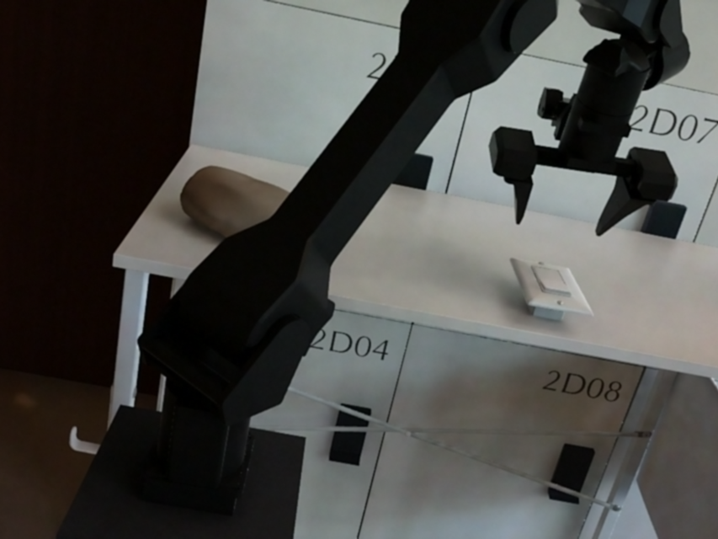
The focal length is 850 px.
The distance of the spot at (466, 408) from the light switch at (536, 282) is about 0.53 metres.
The distance of the spot at (288, 133) from the spot at (120, 335) is about 0.44 metres.
The distance of the spot at (513, 465) from the spot at (671, 410) is about 0.28 metres.
The distance of the spot at (191, 504) from the spot at (353, 107) is about 0.76 metres.
The camera's distance to the light switch at (536, 282) comes out to 0.92 metres.
The scene depth at the spot at (191, 504) is 0.55 metres.
Relative to the camera, the spot at (513, 465) is deeper than the spot at (353, 107) by 0.24 metres.
The distance between the lens and the spot at (671, 410) is 1.32 metres.
